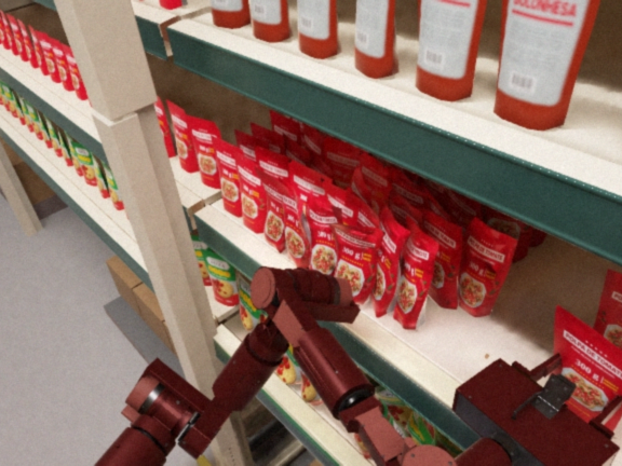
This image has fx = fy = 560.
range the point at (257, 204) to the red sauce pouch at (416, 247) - 37.7 centimetres
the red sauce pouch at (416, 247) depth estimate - 92.1 centimetres
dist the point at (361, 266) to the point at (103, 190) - 138.6 centimetres
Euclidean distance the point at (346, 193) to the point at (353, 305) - 22.8 centimetres
